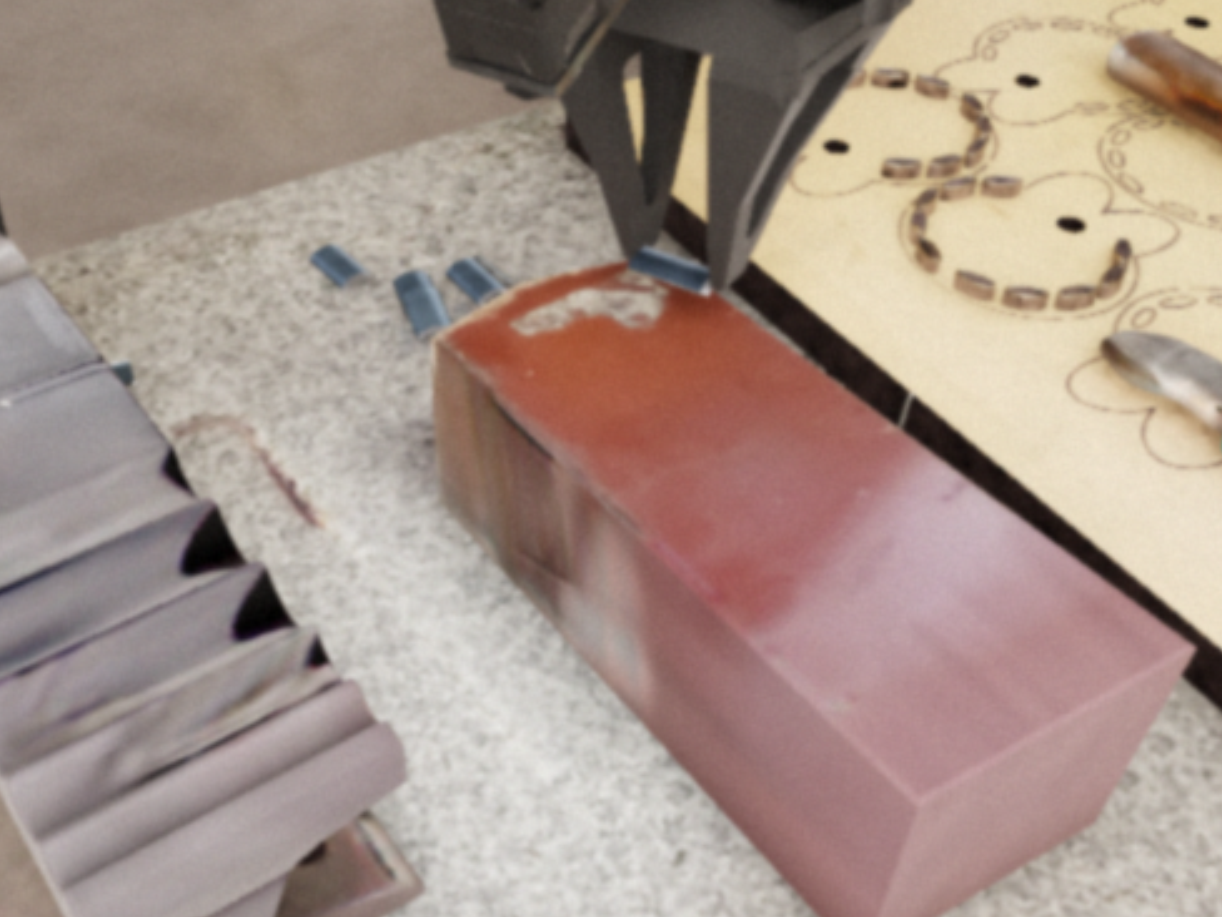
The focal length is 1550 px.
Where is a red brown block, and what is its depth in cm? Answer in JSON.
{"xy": [835, 737], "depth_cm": 32.2}
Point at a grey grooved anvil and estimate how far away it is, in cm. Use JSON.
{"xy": [93, 848], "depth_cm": 24.5}
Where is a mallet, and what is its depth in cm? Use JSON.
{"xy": [1155, 68], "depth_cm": 58.1}
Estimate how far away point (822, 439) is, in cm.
38.4
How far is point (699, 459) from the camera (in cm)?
38.0
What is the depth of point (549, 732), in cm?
40.0
